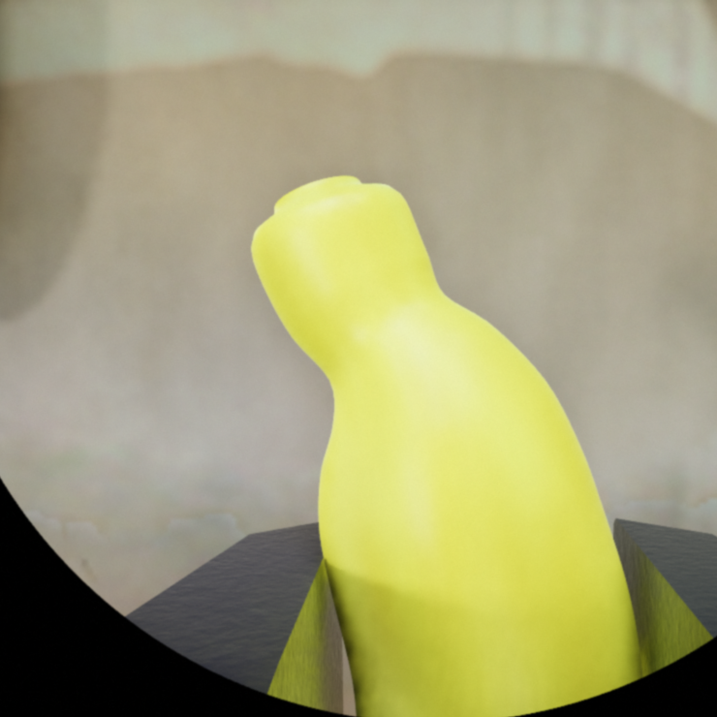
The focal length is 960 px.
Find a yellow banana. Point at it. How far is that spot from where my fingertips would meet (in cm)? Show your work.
Where the fingertips would meet: at (476, 658), depth ≈ 8.4 cm
Yellow banana: at (476, 600), depth ≈ 6.1 cm
Ahead = object depth - fingertip depth = 6.1 - 8.4 = -2.3 cm
Right of the fingertips ≈ -0.1 cm
Down from the fingertips ≈ -1.0 cm
Distance = sqrt(ahead^2 + right^2 + down^2) = sqrt((-2.3)^2 + (-0.1)^2 + (-1.0)^2) = 2.5 cm
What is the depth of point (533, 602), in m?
0.06
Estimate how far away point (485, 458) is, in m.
0.06
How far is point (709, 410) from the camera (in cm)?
12.9
